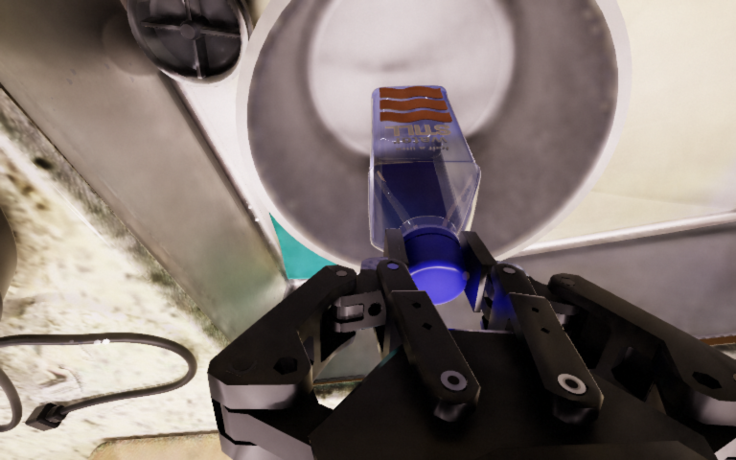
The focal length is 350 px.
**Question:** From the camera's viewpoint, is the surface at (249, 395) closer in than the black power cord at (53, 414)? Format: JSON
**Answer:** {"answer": true}

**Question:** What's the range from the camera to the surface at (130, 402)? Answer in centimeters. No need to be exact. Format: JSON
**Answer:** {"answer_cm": 35}

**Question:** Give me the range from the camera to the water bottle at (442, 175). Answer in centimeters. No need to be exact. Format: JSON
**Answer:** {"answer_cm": 18}

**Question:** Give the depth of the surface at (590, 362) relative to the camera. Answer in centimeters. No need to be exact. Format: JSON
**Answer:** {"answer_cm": 12}

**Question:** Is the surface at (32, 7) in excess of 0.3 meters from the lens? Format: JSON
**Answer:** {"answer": false}

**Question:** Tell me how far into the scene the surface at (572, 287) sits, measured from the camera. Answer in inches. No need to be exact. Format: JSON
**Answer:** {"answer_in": 5}

